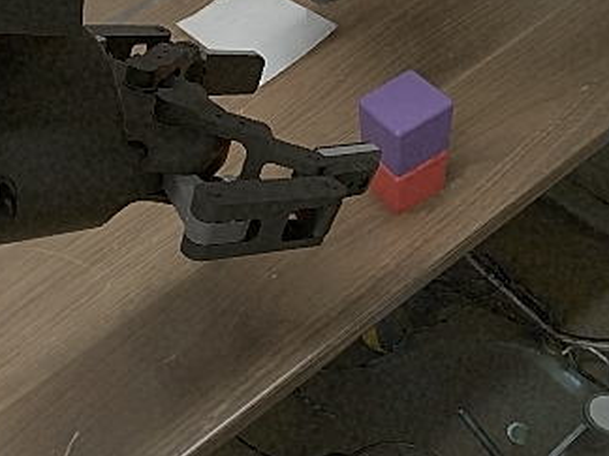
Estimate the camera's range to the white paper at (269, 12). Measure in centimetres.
54.4cm

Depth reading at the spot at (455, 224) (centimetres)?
36.8cm

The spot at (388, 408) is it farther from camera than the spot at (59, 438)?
yes

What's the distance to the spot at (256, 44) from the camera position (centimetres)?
51.8cm

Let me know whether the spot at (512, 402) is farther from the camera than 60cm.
yes

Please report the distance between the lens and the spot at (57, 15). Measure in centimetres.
11.4cm

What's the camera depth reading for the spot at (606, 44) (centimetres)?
44.5cm

